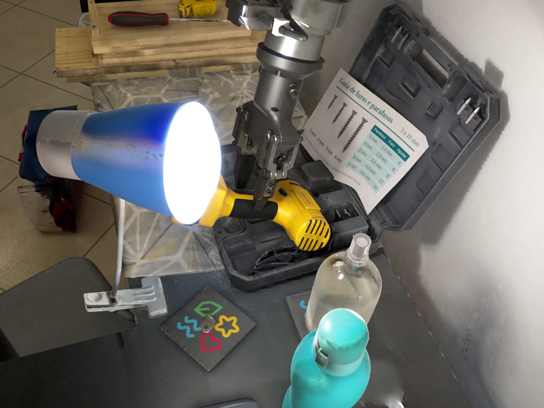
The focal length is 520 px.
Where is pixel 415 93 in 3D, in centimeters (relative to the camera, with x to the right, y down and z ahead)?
(20.1, -15.6, 72.9)

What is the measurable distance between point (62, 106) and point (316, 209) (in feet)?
5.577

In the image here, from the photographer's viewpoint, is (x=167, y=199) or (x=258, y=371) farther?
(x=258, y=371)

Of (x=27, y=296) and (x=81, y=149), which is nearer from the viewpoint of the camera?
(x=81, y=149)

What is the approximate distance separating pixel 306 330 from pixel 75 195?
1167 mm

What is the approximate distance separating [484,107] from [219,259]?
0.396 metres

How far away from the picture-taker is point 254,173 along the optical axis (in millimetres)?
803

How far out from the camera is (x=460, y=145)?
65.9 cm

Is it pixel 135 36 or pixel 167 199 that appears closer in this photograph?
pixel 167 199

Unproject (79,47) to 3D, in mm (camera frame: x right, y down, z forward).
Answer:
(-369, -299, 992)

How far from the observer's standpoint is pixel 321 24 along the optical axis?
51.6cm

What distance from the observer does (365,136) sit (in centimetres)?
78.0

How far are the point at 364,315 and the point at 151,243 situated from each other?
12.72 inches

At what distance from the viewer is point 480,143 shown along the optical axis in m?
0.628

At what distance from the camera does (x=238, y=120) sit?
0.627 metres

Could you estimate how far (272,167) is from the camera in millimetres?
589

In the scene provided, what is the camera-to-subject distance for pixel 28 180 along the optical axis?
147.4cm
